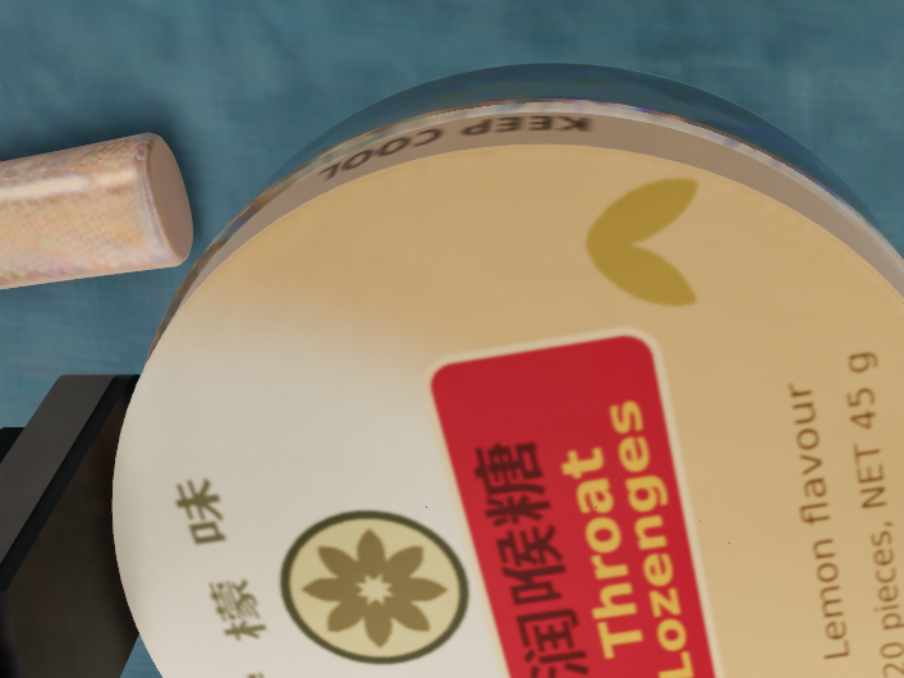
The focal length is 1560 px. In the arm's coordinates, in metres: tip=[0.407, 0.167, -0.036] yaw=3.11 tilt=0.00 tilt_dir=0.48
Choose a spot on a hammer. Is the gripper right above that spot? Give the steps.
Hammer: pixel (37, 209)
Spot straight below the gripper: (561, 408)
Offset right in the picture ≈ -0.109 m
Offset up in the picture ≈ -0.037 m, ignoring height (the point only appears above the landing spot because of the viewpoint)
Picture right, in the arm's axes = (cos(yaw), sin(yaw)) = (cos(3.11), sin(3.11)) = (-1.000, 0.032)
Picture up, in the arm's axes = (-sin(yaw), cos(yaw)) = (-0.032, -1.000)
Move = offset right × picture right + offset up × picture up = -0.109 × (-1.000, 0.032) + (-0.037) × (-0.032, -1.000) = (0.110, 0.034) m
Goal = tip + move = (0.407, 0.167) + (0.110, 0.034) = (0.517, 0.201) m
Distance to move = √(0.110² + 0.034²) = 0.115 m
Lined up (within 0.02 m)? 0.115 ≥ 0.02, so no
